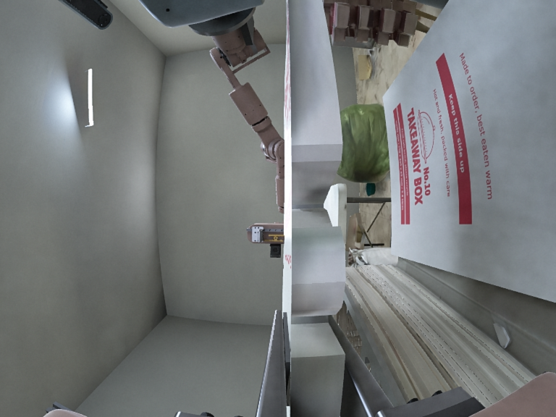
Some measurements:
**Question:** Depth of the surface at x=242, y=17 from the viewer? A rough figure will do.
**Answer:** 42 cm

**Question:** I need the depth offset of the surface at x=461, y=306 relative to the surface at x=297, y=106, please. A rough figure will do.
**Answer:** 19 cm

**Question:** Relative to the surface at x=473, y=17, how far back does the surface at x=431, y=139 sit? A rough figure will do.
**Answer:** 17 cm

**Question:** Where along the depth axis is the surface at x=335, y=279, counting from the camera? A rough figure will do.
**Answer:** 7 cm

